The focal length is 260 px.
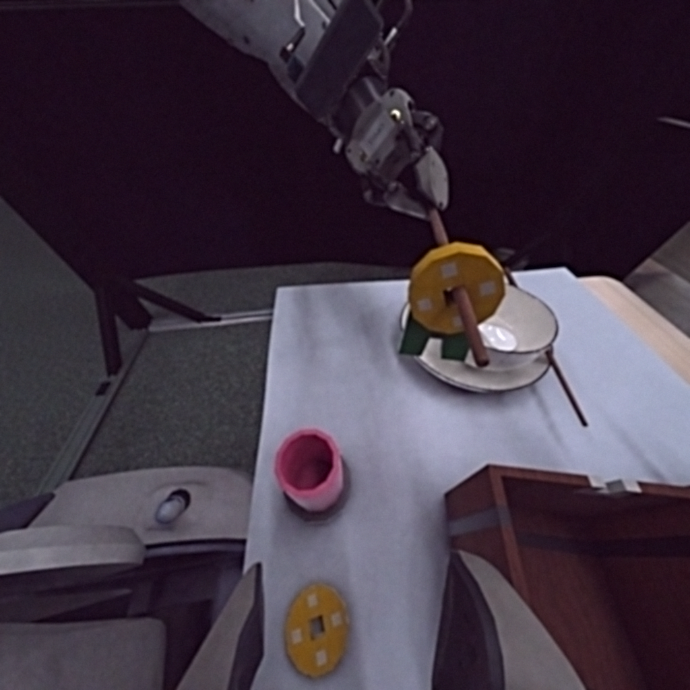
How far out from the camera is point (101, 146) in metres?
1.073

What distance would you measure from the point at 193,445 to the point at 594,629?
1032 mm

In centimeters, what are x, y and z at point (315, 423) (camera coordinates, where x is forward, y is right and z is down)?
(28.4, -3.2, 8.6)

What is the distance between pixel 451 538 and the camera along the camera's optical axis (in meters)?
0.211

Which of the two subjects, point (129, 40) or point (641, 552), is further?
point (129, 40)

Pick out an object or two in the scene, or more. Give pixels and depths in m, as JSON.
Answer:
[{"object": "brown chopstick", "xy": [471, 331], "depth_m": 0.092}, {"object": "yellow disc", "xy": [328, 643], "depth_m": 0.173}, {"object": "pink cylindrical container", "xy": [310, 454], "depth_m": 0.238}]

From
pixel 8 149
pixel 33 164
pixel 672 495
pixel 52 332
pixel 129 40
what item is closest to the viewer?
pixel 672 495

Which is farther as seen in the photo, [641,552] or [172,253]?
[172,253]

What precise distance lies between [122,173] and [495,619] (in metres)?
1.707

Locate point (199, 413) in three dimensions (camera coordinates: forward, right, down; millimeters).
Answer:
(989, -554, 261)

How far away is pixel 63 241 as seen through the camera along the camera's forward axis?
90.7 cm

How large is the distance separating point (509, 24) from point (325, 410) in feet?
4.567

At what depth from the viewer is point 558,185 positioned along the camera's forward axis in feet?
4.287

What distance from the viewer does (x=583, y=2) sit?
87.9cm

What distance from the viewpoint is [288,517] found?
0.230 metres

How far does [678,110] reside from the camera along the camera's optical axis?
853 mm

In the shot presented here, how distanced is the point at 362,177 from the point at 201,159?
49.79 inches

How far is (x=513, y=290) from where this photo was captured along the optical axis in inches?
12.31
